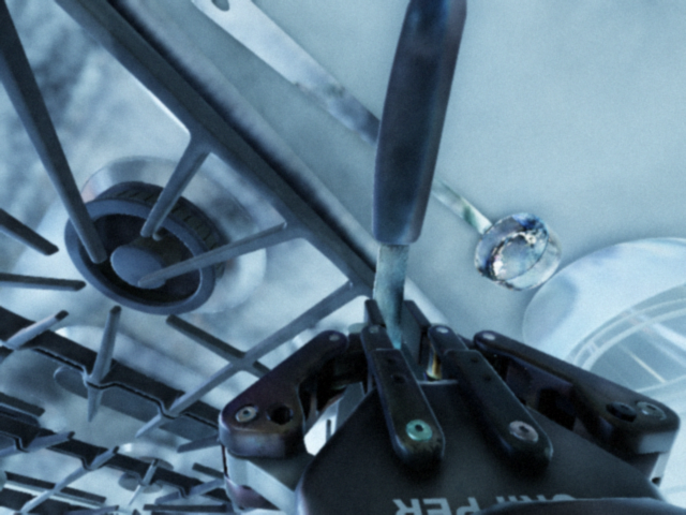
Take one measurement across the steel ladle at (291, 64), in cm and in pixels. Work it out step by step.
Actual size ~ 1.8 cm
Endpoints: (283, 75), (303, 50)
Size in pixels = sqrt((303 - 283)**2 + (75 - 50)**2) = 32 px
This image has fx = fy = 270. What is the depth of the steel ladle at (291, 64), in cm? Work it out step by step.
Depth = focal length * actual size / size in pixels = 270 * 1.8 / 32 = 15.2 cm
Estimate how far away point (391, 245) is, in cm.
15.1
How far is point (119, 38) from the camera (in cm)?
11.8
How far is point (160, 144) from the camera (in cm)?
21.1
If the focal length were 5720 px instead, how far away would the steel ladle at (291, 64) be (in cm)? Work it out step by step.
Depth = focal length * actual size / size in pixels = 5720 * 1.8 / 32 = 321.8 cm
